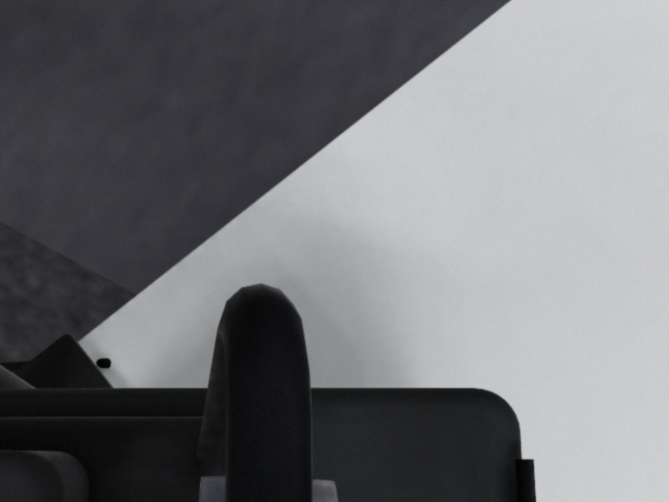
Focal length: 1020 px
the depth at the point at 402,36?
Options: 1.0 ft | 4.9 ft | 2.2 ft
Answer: 4.9 ft
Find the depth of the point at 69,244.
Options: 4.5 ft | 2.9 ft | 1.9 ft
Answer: 4.5 ft
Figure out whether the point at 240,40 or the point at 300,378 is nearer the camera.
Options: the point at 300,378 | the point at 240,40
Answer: the point at 300,378
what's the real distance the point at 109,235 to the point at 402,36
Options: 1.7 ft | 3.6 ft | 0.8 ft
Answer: 1.7 ft
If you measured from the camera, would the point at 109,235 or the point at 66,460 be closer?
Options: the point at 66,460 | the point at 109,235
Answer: the point at 66,460
